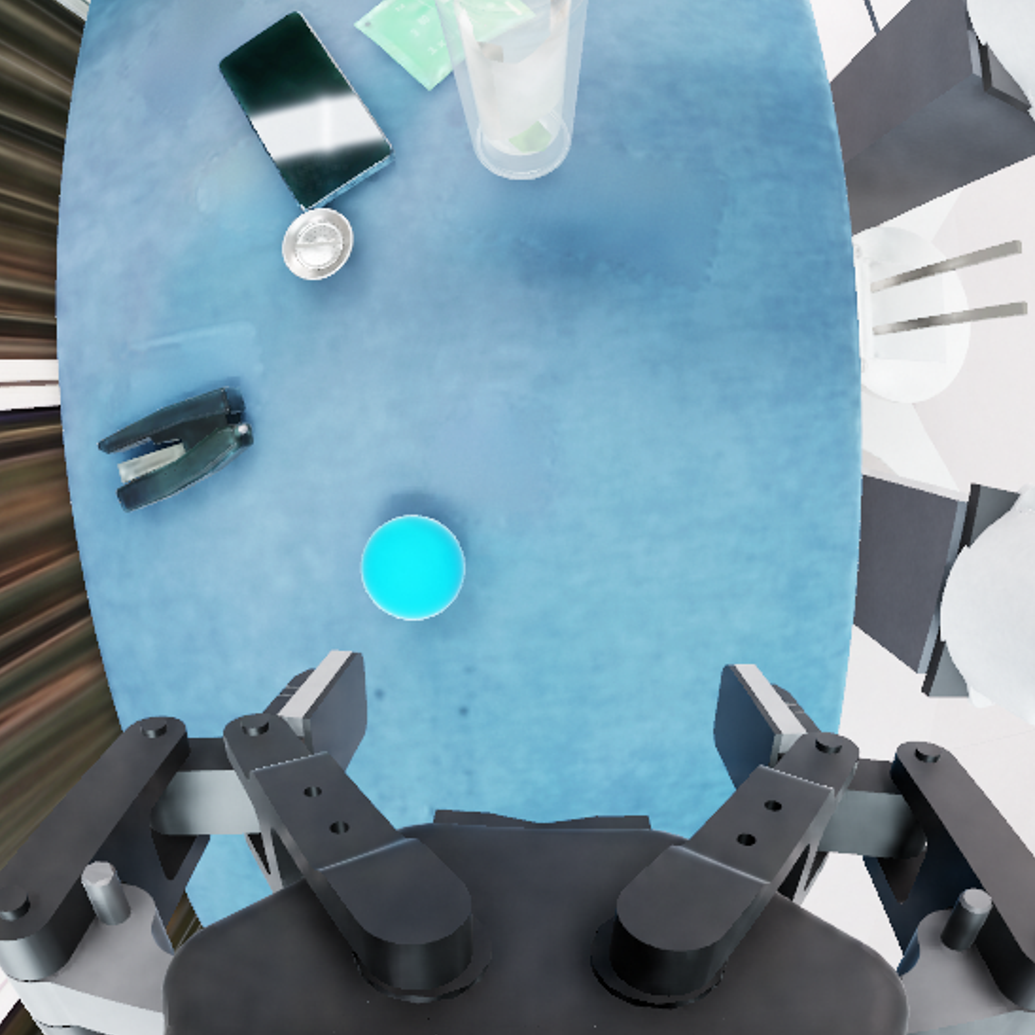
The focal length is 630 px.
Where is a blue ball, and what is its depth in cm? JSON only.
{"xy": [394, 574], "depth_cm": 34.4}
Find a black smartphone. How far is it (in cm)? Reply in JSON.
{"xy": [298, 99], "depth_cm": 33.2}
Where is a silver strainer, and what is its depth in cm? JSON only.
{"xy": [324, 229], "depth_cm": 34.1}
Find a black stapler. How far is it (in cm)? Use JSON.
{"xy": [224, 434], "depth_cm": 36.6}
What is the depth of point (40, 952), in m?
0.045
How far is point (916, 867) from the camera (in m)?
0.087
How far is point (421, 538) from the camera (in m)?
0.351
